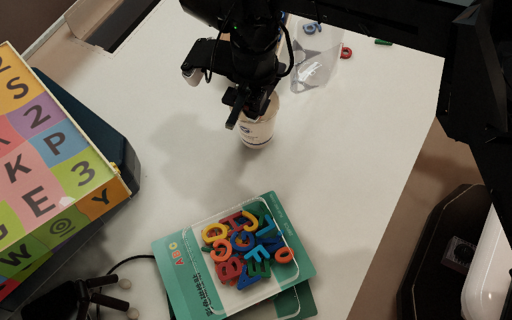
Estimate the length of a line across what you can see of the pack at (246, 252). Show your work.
Real size ≈ 18.7 cm
Edges: (166, 289), (295, 231)
Size in the image = √((295 − 166)² + (289 − 231)²) = 141 px
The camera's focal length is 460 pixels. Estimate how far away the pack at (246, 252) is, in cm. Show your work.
Depth = focal length × real size ÷ size in the image = 460 × 18.7 ÷ 141 = 61.0 cm
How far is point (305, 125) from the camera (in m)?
0.738
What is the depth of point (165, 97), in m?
0.780
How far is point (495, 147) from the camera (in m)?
0.378
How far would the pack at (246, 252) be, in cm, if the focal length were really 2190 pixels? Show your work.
Depth = focal length × real size ÷ size in the image = 2190 × 18.7 ÷ 141 = 290.4 cm
